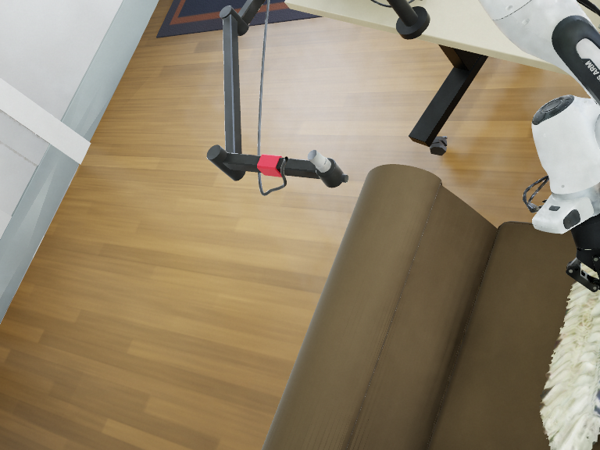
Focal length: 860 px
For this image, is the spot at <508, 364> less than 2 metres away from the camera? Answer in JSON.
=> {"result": true}
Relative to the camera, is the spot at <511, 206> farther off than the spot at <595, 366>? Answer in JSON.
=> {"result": true}
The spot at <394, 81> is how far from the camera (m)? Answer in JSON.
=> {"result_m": 2.92}
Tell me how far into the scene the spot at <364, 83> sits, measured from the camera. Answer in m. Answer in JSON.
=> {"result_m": 3.01}
